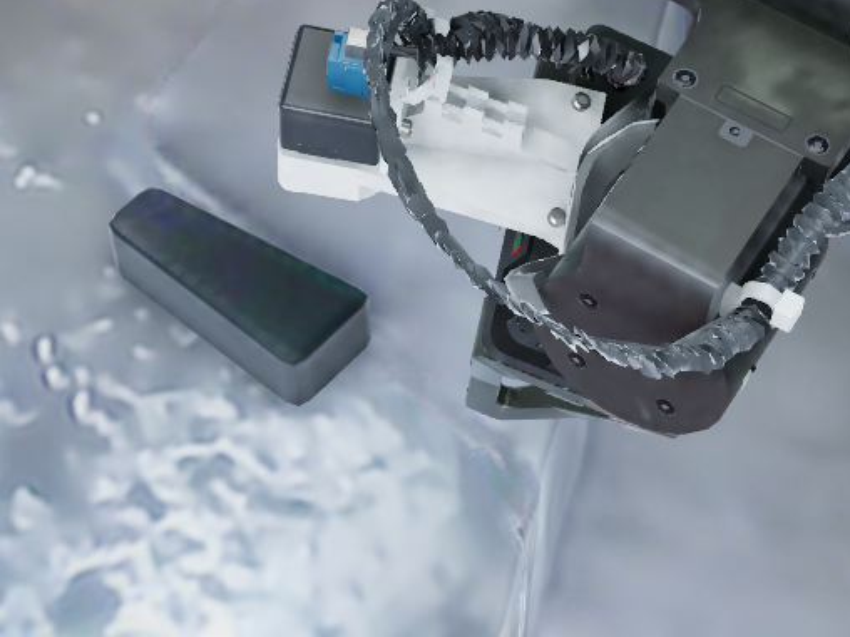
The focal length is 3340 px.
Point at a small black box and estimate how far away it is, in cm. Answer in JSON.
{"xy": [231, 303], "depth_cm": 112.1}
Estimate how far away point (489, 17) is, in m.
0.94
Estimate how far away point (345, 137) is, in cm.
93.5
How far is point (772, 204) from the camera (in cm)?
82.7
